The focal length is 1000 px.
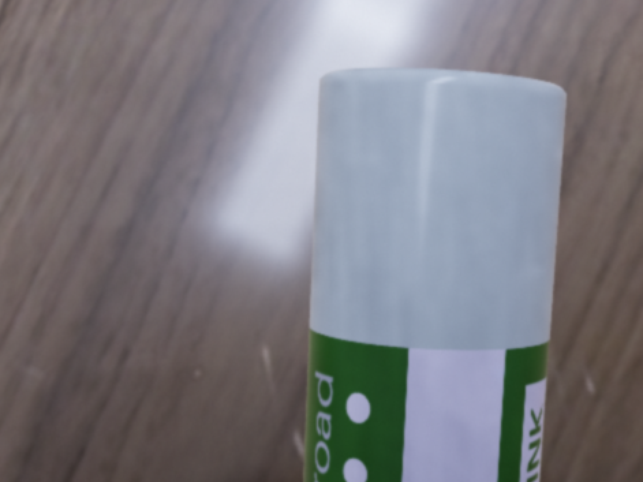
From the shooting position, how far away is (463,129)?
65 mm

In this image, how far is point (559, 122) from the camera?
0.069m

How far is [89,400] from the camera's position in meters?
0.206

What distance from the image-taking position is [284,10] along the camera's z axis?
0.199 metres

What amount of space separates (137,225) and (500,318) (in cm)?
14.5

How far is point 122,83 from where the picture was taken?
0.667 feet

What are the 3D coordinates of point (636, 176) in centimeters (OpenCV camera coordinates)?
(6.2, -1.3, 19.1)

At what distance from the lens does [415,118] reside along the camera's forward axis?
0.065 metres

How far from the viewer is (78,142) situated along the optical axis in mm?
205

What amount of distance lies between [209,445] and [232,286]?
0.104 ft

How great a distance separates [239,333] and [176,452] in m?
0.026

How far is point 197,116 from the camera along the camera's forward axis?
20.2cm

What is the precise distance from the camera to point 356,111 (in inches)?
2.65

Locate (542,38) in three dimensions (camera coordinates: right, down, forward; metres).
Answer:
(0.043, -0.040, 0.193)

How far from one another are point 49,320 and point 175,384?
0.027 metres

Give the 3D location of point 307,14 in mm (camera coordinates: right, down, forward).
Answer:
(-2, -44, 198)

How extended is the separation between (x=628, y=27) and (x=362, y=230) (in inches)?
5.59
